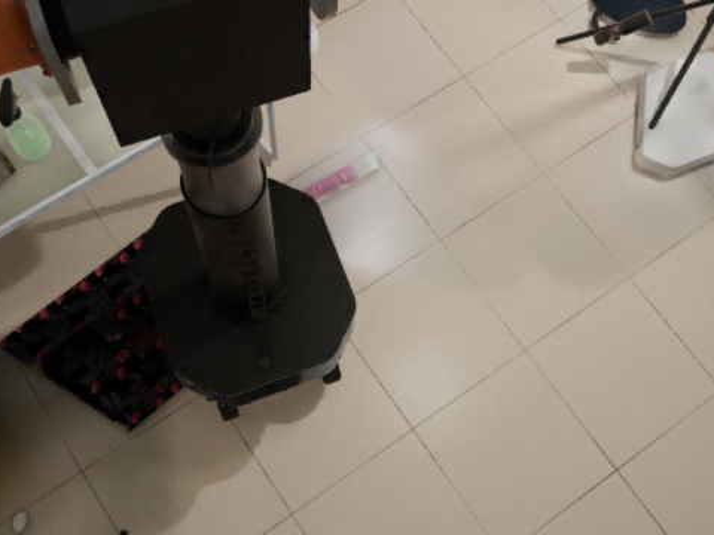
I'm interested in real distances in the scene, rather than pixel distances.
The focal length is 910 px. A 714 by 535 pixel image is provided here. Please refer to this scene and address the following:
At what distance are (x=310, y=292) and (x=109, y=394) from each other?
706mm

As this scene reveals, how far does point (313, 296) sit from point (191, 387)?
383 millimetres

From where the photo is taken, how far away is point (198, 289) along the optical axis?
7.163 feet

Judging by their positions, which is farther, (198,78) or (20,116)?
(20,116)

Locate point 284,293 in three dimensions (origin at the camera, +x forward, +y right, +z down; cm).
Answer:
(218.9, -17.4, 6.3)

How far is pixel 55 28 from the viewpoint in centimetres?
106.3

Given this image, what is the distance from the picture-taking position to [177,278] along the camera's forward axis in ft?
7.185

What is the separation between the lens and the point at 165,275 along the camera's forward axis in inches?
86.27

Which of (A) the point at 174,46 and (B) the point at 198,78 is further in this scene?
(B) the point at 198,78

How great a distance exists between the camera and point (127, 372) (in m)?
2.520

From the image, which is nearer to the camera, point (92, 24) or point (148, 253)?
point (92, 24)

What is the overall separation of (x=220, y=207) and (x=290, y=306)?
0.622 m

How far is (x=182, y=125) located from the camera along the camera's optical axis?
1247mm

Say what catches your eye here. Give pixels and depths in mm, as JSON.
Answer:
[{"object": "green spray bottle", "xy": [31, 134], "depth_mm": 1892}, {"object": "black tripod stand", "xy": [604, 34], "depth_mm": 2778}]

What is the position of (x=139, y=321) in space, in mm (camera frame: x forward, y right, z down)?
(2570, -617, 154)

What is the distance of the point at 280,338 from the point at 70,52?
1153 mm

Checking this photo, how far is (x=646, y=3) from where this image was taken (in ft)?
9.671

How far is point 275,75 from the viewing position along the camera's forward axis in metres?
1.215
